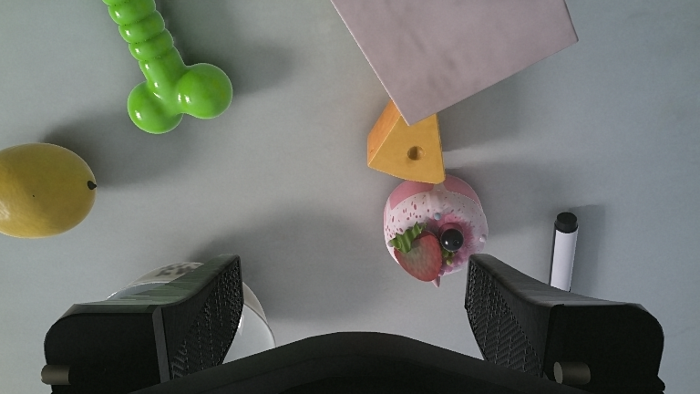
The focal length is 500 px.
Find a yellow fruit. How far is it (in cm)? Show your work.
Pixel: (48, 175)
Endpoints: (48, 143), (48, 236)
Size in pixels = 236 - 143 = 93 px
Real size ≈ 5.6 cm
Depth = focal length × real size / size in pixels = 500 × 5.6 / 93 = 30.1 cm
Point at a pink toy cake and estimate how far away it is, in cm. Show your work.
Pixel: (426, 243)
Endpoints: (397, 261), (471, 187)
Size in pixels = √((471 - 397)² + (261 - 187)²) = 105 px
Real size ≈ 6.9 cm
Depth = focal length × real size / size in pixels = 500 × 6.9 / 105 = 32.9 cm
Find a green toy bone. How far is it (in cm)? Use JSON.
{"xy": [211, 98], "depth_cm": 27.1}
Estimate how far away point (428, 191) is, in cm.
31.5
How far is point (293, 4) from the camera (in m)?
0.268
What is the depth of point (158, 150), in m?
0.328
